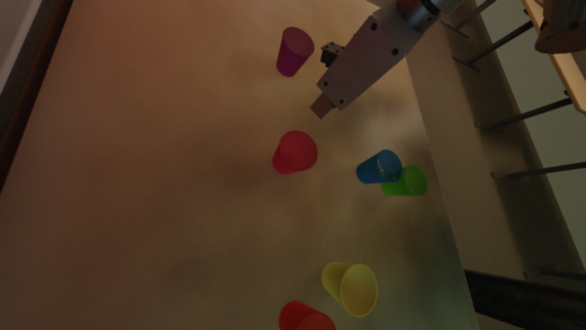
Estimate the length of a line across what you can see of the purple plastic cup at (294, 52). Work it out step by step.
True span ≈ 6.9 cm
Opposite edges: (279, 49), (309, 56)
Span in pixels = √((309 - 279)² + (56 - 49)²) = 31 px
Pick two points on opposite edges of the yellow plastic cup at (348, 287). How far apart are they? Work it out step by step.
True span ≈ 7.6 cm
Opposite edges: (336, 300), (368, 267)
Span in pixels = √((368 - 336)² + (300 - 267)²) = 46 px
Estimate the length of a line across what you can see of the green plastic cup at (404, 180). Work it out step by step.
True span ≈ 6.6 cm
Opposite edges: (404, 167), (404, 195)
Span in pixels = 195 - 167 = 28 px
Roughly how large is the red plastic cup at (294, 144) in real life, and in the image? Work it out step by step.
True span ≈ 7.7 cm
Opposite edges: (294, 130), (294, 172)
Span in pixels = 172 - 130 = 42 px
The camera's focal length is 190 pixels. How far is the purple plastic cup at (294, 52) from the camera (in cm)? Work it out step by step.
Distance from the camera = focal length × true span / span in pixels = 190 × 6.9 / 31 = 42.3 cm
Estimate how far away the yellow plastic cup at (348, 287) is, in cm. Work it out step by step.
Distance from the camera = focal length × true span / span in pixels = 190 × 7.6 / 46 = 31.4 cm
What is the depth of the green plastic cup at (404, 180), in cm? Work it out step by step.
Distance from the camera = focal length × true span / span in pixels = 190 × 6.6 / 28 = 44.8 cm
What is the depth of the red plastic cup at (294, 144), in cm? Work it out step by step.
Distance from the camera = focal length × true span / span in pixels = 190 × 7.7 / 42 = 34.8 cm
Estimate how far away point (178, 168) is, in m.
0.325
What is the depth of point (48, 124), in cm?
27.6
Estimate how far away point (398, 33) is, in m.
0.161
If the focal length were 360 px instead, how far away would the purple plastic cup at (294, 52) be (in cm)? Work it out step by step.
Distance from the camera = focal length × true span / span in pixels = 360 × 6.9 / 31 = 80.1 cm
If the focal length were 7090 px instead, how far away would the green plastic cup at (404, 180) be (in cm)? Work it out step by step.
Distance from the camera = focal length × true span / span in pixels = 7090 × 6.6 / 28 = 1671.2 cm
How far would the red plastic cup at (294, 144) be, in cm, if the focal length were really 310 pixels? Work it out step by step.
Distance from the camera = focal length × true span / span in pixels = 310 × 7.7 / 42 = 56.8 cm
